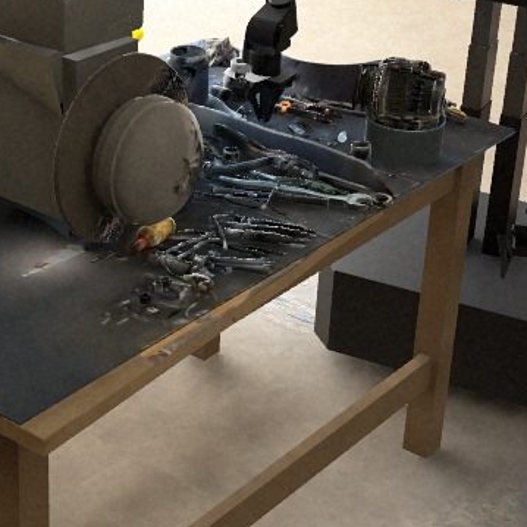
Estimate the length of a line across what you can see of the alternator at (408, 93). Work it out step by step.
Physical span ≈ 16.9 cm
Edge pixels: (353, 93), (444, 93)
Span in the image = 444 - 353 = 91 px
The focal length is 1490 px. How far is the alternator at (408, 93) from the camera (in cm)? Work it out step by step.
Distance = focal length · physical span / span in the image = 1490 · 16.9 / 91 = 276.7 cm
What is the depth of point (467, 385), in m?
3.33
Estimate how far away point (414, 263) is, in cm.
343.1
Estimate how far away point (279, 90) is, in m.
2.82
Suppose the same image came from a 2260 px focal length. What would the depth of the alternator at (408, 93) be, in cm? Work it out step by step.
Distance = focal length · physical span / span in the image = 2260 · 16.9 / 91 = 419.7 cm
